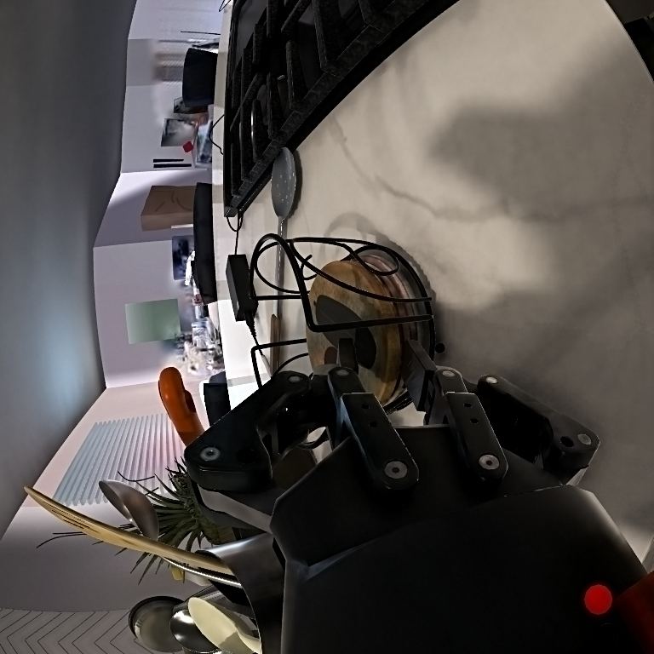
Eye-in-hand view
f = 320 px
Let me check the distance from the black looping wire at pixel (298, 272) to the black stove grate at pixel (374, 12). Give it in cm.
Answer: Roughly 18.1 centimeters
How far is the steel ladle at pixel (140, 515) from me, looking through this camera? Give it in cm.
Answer: Roughly 18.6 centimeters
How far away does the spot at pixel (408, 378) sit from the point where this was shot? Give it in cm.
Answer: Roughly 15.6 centimeters
Estimate how far the spot at pixel (207, 387) lies from the steel ladle at pixel (140, 515) in the physical scene. Give it in cm.
Answer: Roughly 92.7 centimeters
How far does the camera sit from the spot at pixel (207, 387)? Give it in cm.
Answer: Roughly 106.7 centimeters
So how far away from us is the black looping wire at pixel (298, 272) in this picture? Give it in cm.
Answer: Roughly 14.1 centimeters
